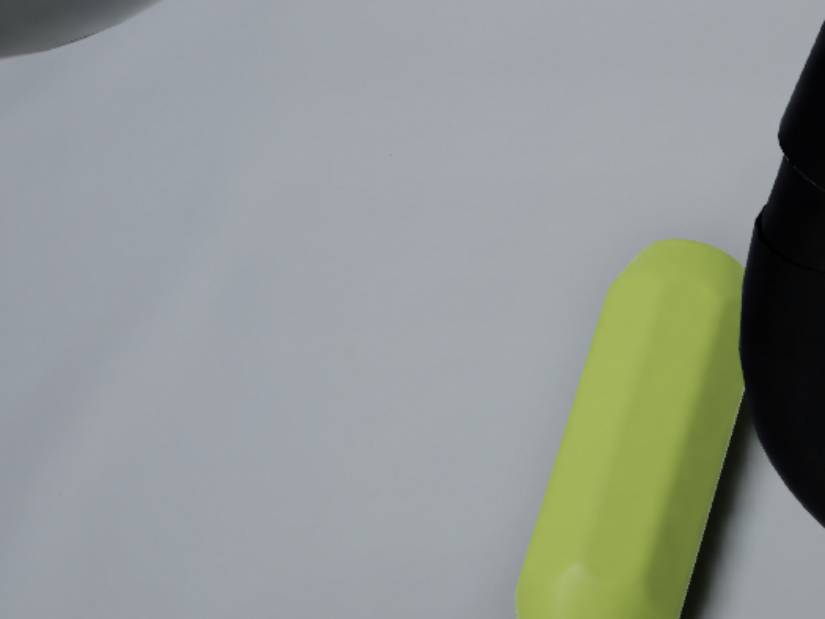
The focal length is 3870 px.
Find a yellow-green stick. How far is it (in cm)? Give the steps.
Position in the image: (648, 470)
Edges: (561, 442), (716, 486)
Apparent size = √((716 − 561)² + (486 − 442)²) = 161 px
True size ≈ 1.8 cm
Depth = focal length × true size ÷ apparent size = 3870 × 1.8 ÷ 161 = 43.3 cm
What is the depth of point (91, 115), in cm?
56.8
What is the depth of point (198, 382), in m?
0.515
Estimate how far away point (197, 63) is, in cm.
55.8
